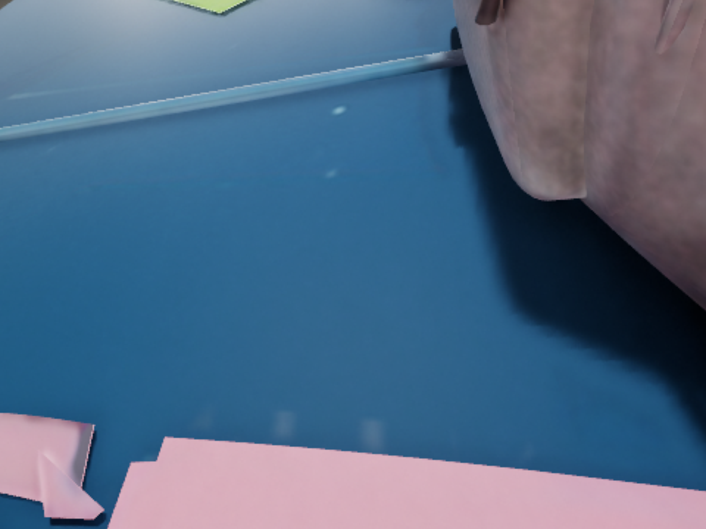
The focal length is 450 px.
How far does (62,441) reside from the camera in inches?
4.27

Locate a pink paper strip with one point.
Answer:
[5, 456]

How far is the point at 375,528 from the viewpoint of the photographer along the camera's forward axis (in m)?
0.096

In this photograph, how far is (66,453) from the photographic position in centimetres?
10.7

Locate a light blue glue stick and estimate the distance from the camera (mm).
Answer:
(421,60), 191 mm

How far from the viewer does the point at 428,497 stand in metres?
0.099
